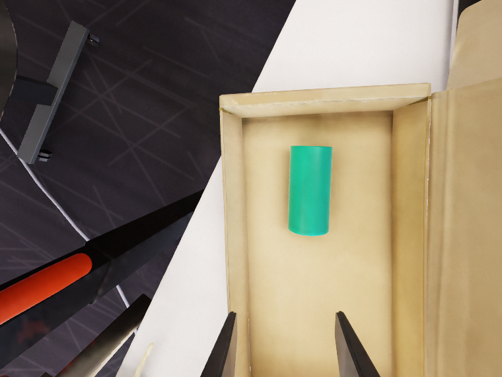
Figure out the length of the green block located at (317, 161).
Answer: 5.9 centimeters
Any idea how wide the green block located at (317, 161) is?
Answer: 2.8 centimeters
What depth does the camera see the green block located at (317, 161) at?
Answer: 14.8 centimeters
